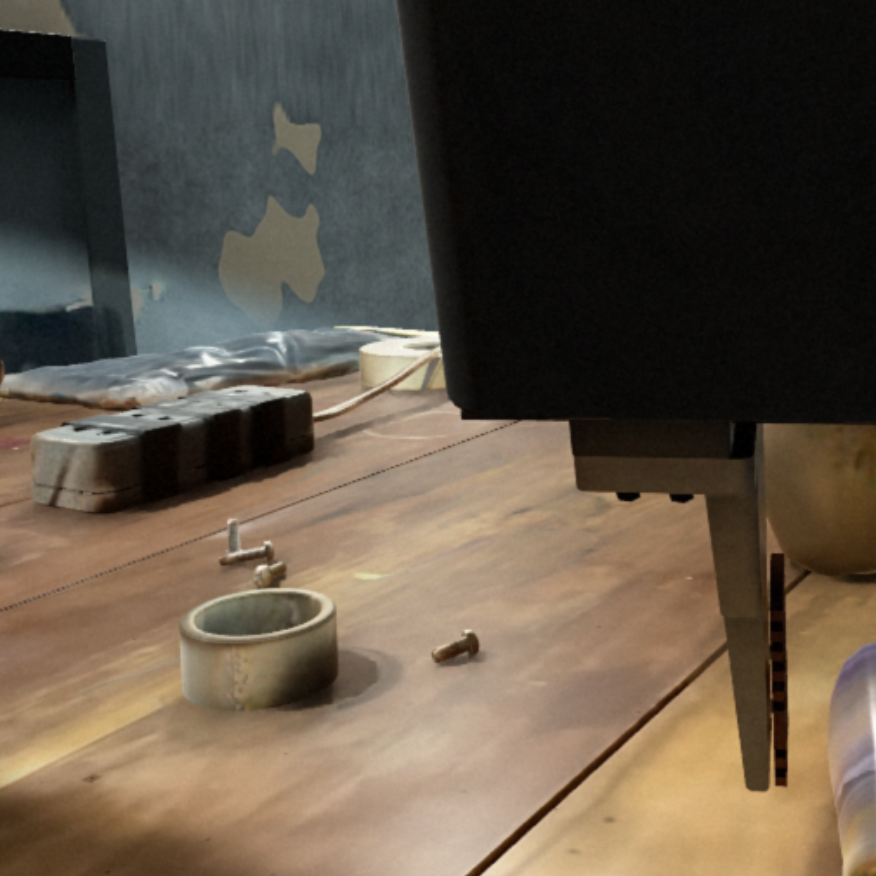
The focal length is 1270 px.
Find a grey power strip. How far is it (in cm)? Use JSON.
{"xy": [144, 474], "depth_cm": 51.0}
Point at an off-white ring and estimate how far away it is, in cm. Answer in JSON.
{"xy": [278, 661], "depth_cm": 31.4}
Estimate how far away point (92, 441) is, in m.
0.502
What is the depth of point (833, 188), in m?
0.161
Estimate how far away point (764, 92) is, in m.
0.158
